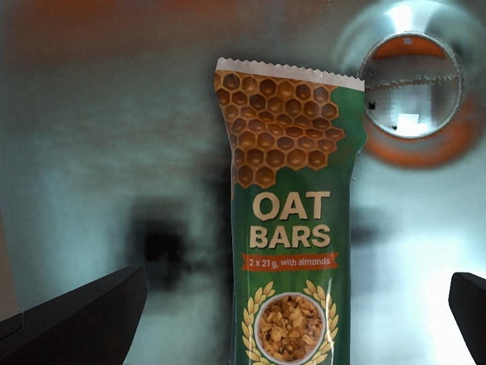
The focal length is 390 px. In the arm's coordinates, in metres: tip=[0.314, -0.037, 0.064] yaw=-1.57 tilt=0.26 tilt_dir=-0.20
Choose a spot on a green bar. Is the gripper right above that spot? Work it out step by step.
Green bar: pixel (299, 192)
Spot straight below the gripper: (292, 274)
Gap right in the picture ≈ 0.002 m
Gap up in the picture ≈ 0.026 m
Picture right, in the arm's axes = (cos(yaw), sin(yaw)) = (cos(-1.57), sin(-1.57)) = (0.001, -1.000)
Picture up, in the arm's axes = (-sin(yaw), cos(yaw)) = (1.000, 0.001)
Move = gap right * picture right + gap up * picture up = 0.002 * (0.001, -1.000) + 0.026 * (1.000, 0.001) = (0.026, -0.002) m
New position = tip + move = (0.314, -0.037) + (0.026, -0.002) = (0.340, -0.039) m
Distance to move = sqrt(0.026^2 + (-0.002)^2) = 0.026 m
Lined up (within 0.02 m)? 0.026 >= 0.02, so no
